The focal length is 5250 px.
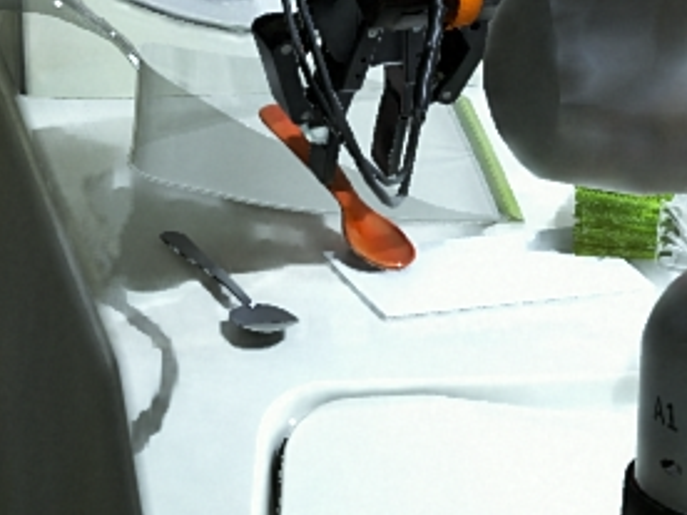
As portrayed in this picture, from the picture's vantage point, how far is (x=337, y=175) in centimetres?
281.1

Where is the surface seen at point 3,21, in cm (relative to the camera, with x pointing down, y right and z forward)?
(-13.9, -19.9, 307.6)

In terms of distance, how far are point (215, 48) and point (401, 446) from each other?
485 mm

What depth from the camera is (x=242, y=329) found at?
2.679 metres

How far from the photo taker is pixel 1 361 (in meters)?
3.108

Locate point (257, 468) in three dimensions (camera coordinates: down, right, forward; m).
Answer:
(0.105, -0.042, 2.597)

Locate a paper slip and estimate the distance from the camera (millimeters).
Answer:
[514, 269], 2761 millimeters

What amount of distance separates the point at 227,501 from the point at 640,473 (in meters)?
0.323

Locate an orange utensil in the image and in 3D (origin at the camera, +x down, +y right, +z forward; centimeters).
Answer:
(369,227), at (-1.6, 1.4, 278.8)

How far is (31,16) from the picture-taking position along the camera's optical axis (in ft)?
9.895

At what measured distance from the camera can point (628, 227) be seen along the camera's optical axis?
109.55 inches

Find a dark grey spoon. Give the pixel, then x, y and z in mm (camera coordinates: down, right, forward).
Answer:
(245, 317), at (31, -50, 2685)

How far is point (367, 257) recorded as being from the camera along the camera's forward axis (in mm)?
2752

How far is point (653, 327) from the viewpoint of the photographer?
230.0 centimetres

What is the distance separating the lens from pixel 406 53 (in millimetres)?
2732

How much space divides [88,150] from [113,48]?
10.9cm

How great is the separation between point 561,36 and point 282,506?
1.466ft

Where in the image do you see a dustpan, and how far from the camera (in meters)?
[225,130], 2.852 meters
